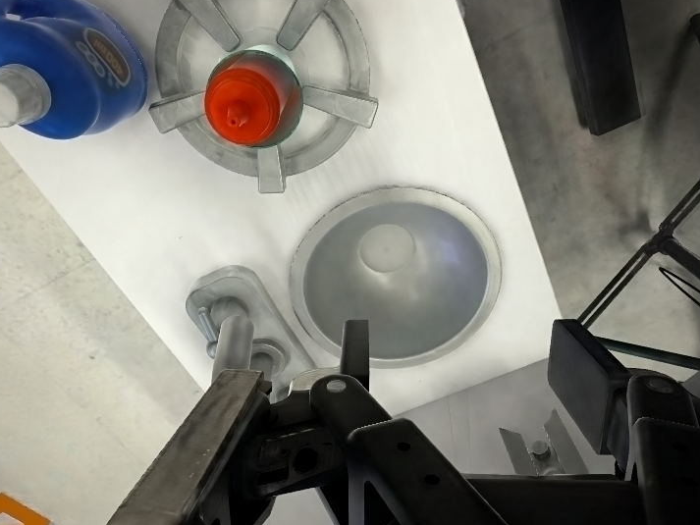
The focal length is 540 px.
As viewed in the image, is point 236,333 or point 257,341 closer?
point 236,333

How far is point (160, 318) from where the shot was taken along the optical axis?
427 millimetres

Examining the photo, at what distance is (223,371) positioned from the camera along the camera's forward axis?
0.117 m

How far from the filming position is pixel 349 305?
1.559 feet

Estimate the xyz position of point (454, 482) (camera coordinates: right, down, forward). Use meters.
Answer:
(0.016, 0.034, 0.083)

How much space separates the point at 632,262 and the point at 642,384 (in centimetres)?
83.8

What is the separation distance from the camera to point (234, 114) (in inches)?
8.93

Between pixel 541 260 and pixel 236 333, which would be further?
pixel 541 260

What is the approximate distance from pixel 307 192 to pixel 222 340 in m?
0.128

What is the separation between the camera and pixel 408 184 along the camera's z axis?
0.383m

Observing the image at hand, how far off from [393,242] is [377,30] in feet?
0.620

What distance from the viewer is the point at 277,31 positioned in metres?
0.319

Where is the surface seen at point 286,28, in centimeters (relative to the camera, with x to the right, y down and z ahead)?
(-3.6, -13.3, 30.6)

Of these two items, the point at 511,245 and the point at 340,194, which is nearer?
the point at 340,194

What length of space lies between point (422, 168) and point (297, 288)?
130 mm

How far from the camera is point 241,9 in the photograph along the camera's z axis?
318mm

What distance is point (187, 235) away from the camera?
15.45 inches
